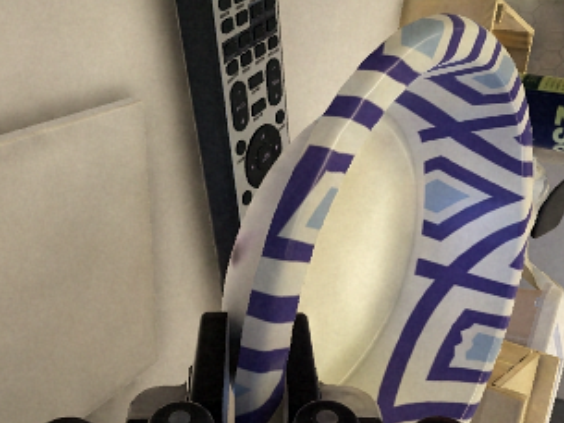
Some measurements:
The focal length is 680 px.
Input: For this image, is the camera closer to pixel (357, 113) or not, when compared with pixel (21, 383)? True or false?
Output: true
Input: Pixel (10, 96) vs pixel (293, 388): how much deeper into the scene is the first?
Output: 71 mm
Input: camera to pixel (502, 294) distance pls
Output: 244 mm
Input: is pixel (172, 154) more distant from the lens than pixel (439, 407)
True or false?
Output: true
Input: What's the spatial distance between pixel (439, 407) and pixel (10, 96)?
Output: 173 mm
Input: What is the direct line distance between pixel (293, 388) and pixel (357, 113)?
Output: 57 mm
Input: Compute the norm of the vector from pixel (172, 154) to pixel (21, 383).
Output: 108 mm
